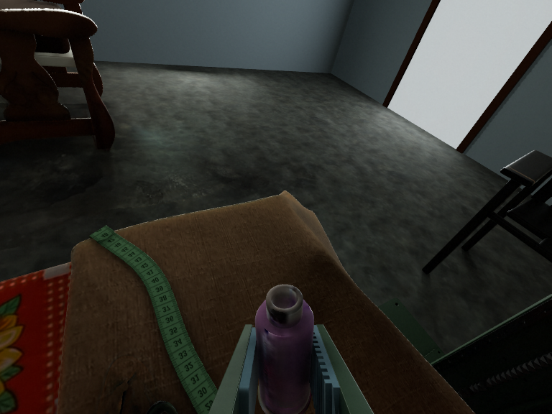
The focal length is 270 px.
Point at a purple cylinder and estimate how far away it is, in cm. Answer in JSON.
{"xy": [282, 325], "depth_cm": 9.9}
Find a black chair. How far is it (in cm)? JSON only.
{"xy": [526, 167], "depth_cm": 101.5}
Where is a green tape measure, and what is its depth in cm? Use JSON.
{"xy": [185, 356], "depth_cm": 20.4}
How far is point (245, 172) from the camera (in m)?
1.661
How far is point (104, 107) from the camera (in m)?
1.409
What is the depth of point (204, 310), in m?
0.236
